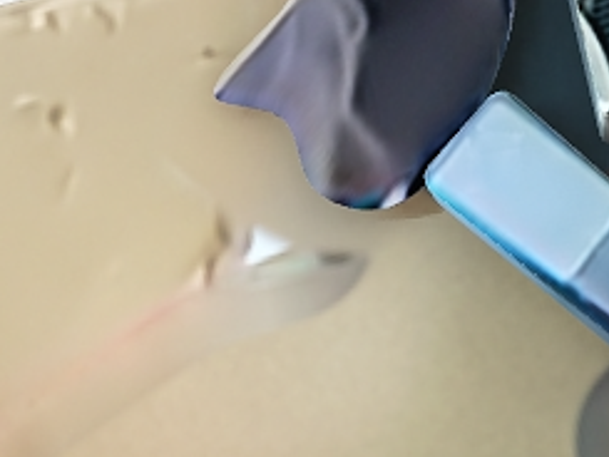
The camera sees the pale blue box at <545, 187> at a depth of 65 cm.
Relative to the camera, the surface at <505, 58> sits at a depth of 70 cm.
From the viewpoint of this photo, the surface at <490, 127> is 66 cm away.
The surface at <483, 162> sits 65 cm from the camera.
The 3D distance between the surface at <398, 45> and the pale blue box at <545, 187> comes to 8 cm.
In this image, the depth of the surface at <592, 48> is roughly 65 cm.
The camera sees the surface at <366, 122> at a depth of 67 cm.
